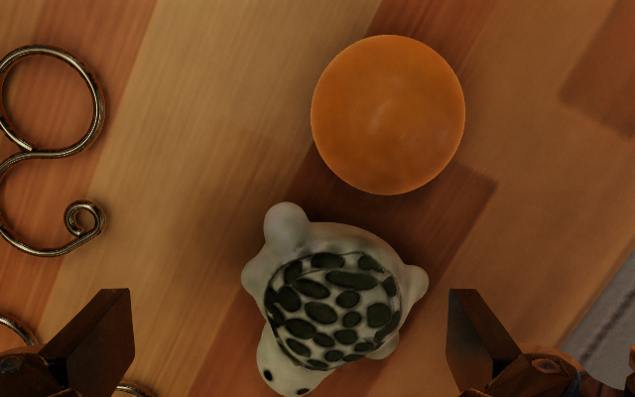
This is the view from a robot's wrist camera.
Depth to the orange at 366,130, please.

About 0.13 meters

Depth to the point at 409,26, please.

About 0.16 meters

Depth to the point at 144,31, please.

About 0.16 meters

